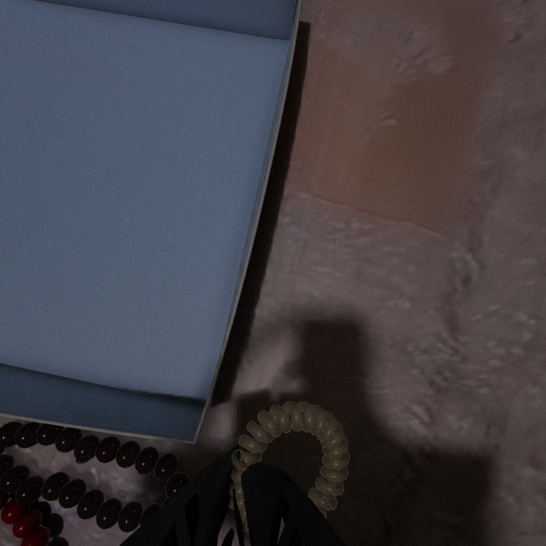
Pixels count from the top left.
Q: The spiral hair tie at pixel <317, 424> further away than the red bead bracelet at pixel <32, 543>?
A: No.
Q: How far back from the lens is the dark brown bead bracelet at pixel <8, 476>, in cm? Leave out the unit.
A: 12.4
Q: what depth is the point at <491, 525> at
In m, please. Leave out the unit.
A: 0.127
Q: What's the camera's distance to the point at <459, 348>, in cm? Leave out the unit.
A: 13.7
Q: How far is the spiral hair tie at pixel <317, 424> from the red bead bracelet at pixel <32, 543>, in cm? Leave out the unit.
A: 13.2
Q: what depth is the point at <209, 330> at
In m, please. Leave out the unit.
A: 0.141
